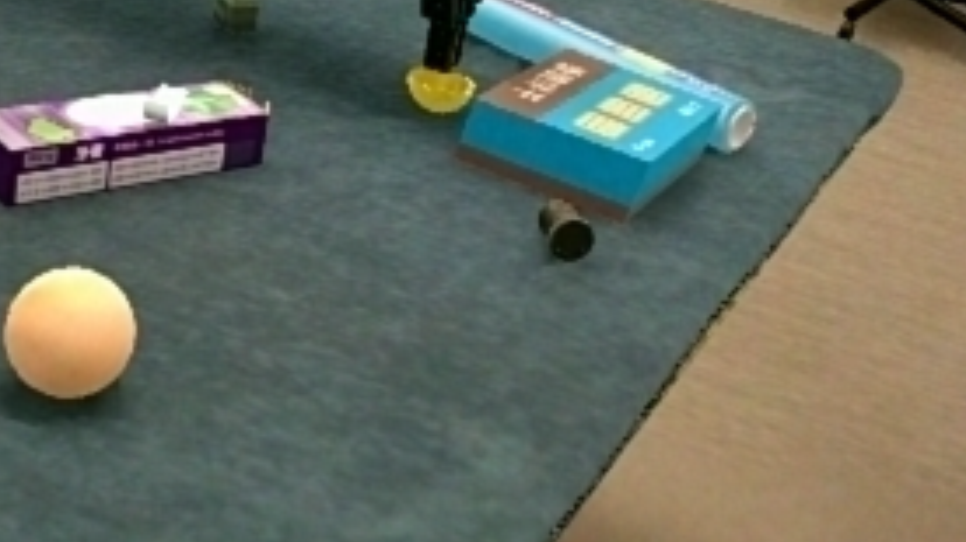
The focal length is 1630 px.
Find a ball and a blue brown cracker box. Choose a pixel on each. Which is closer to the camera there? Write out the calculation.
Ball: at (78, 340), depth ≈ 76.5 cm
Blue brown cracker box: at (526, 120), depth ≈ 111.4 cm
Depths: 76.5 < 111.4
Closer: ball
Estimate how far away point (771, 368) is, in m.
2.51
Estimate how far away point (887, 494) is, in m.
2.23
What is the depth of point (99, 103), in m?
1.04
